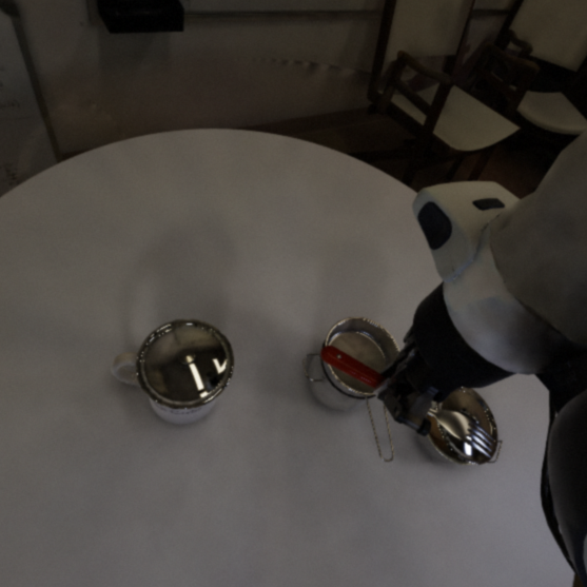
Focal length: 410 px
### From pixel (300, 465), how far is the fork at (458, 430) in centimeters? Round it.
Somewhere around 20 centimeters.

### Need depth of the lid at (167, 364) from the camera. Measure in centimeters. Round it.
That's 42 centimeters.

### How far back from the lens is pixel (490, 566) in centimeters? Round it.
It's 50 centimeters away.

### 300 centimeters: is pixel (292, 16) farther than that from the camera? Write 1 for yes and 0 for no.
0

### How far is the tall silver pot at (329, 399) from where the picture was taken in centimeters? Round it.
Close to 52 centimeters.

